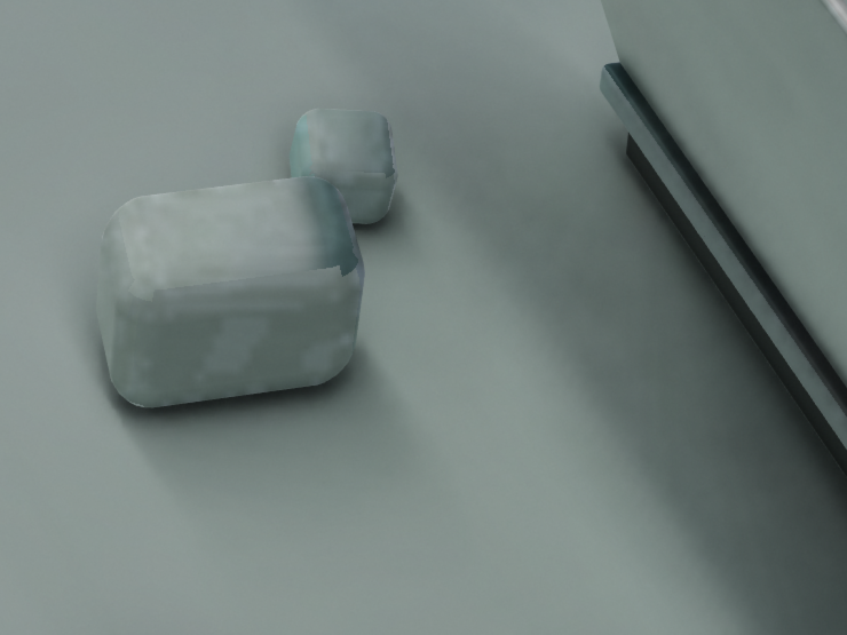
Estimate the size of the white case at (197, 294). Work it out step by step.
Actual span ≈ 7.6 cm
Opposite edges: (96, 308), (364, 272)
Apparent span = √((364 − 96)² + (308 − 272)²) = 270 px
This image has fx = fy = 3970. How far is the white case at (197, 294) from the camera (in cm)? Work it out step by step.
Depth = focal length × actual span ÷ apparent span = 3970 × 7.6 ÷ 270 = 111.7 cm
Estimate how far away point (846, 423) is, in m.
1.119
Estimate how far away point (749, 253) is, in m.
1.166
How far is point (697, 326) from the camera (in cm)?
118.3
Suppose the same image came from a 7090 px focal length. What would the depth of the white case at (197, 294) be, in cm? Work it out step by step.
Depth = focal length × actual span ÷ apparent span = 7090 × 7.6 ÷ 270 = 199.6 cm
